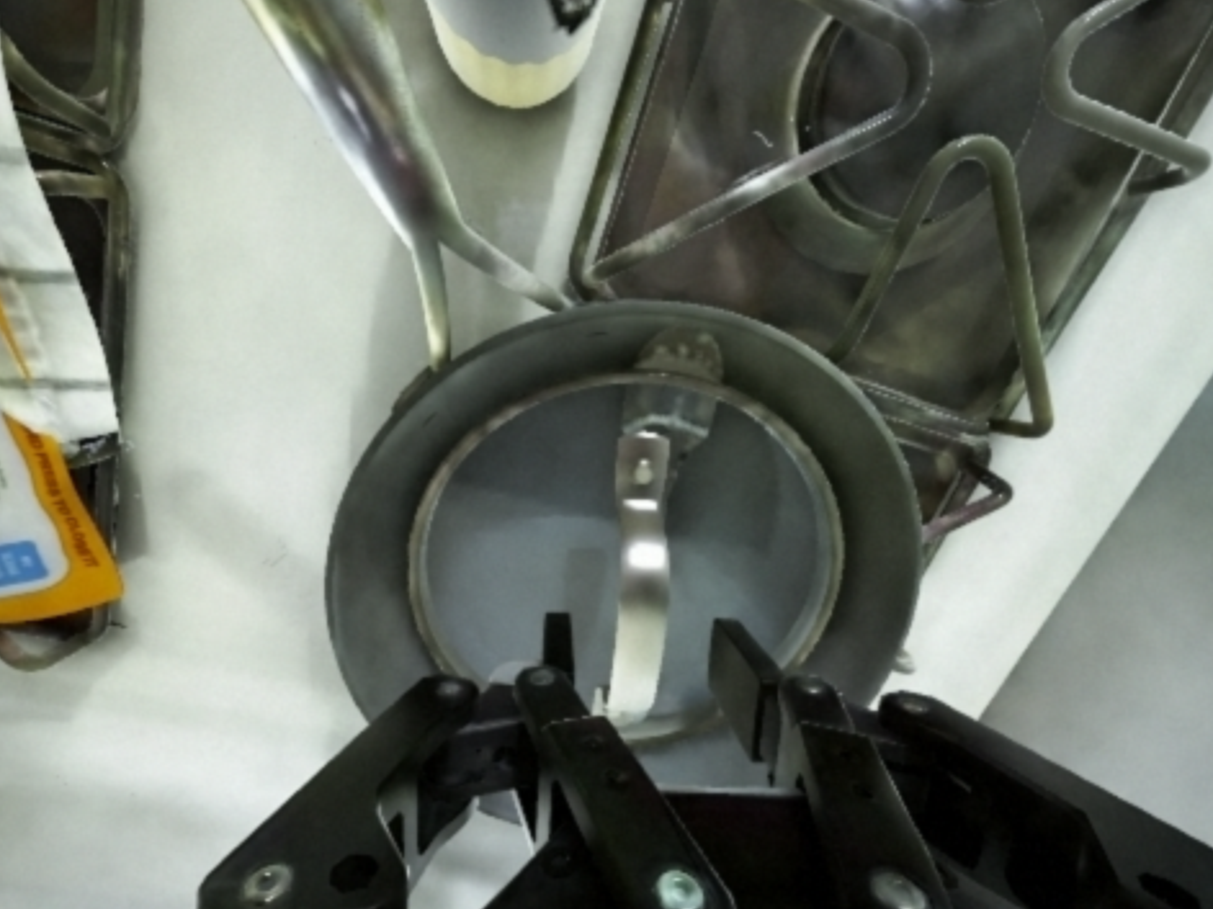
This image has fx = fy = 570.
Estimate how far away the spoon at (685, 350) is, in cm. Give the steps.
Physical size: about 2.4 cm
Endpoints: (647, 344), (720, 357)
Apparent size = sqrt((720 - 647)^2 + (357 - 344)^2) = 74 px
Distance from the camera = focal length * physical size / apparent size = 570 * 2.4 / 74 = 18.5 cm
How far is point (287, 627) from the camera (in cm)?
28.3
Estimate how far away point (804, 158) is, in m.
0.193
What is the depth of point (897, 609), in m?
0.205
